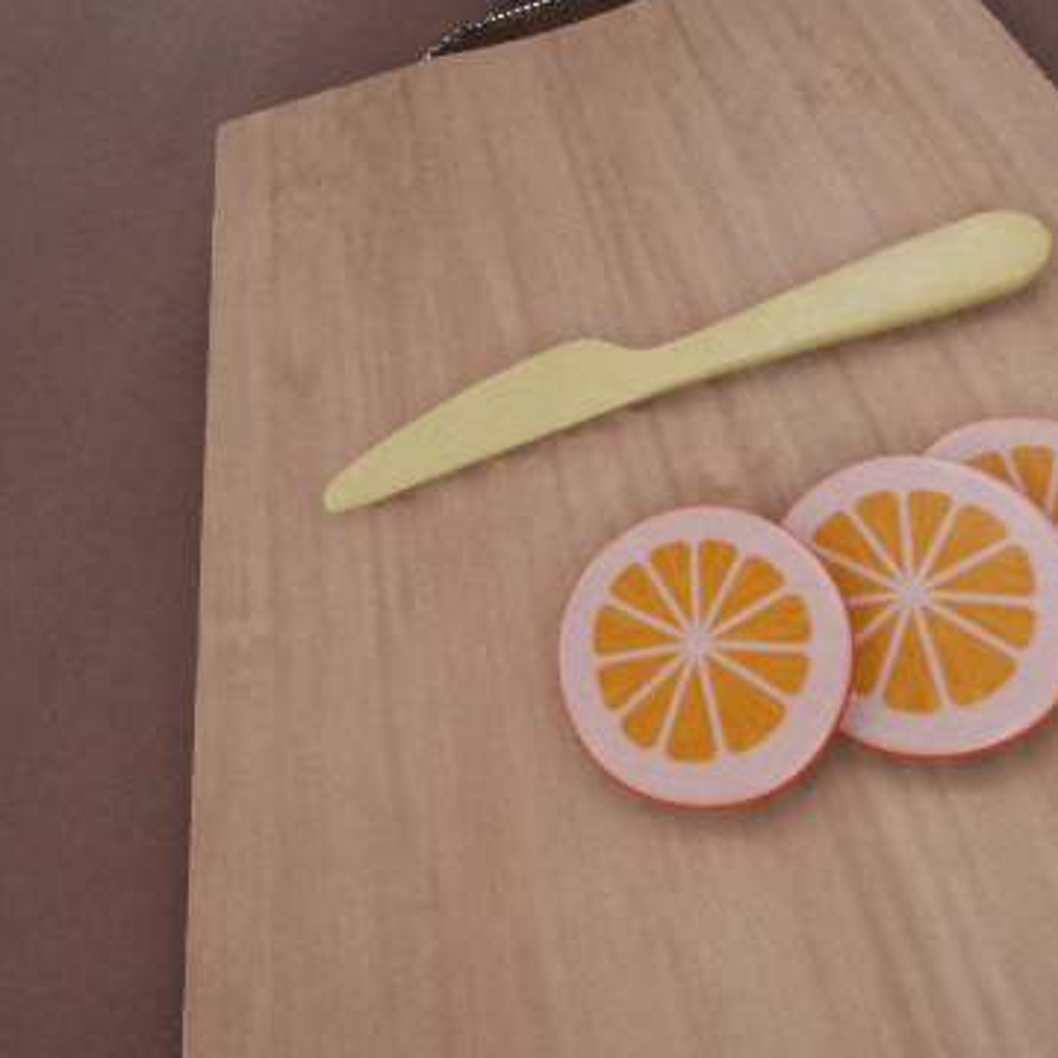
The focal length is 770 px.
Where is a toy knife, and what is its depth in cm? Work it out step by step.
Position in the image: (529, 396)
Edges: (350, 462), (1048, 232)
Span in pixels = √((1048 − 350)² + (462 − 232)²) = 735 px
True span ≈ 16.5 cm
Distance = focal length × true span / span in pixels = 770 × 16.5 / 735 = 17.3 cm
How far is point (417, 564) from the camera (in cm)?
16.7
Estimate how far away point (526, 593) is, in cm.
16.0
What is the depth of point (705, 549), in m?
0.149
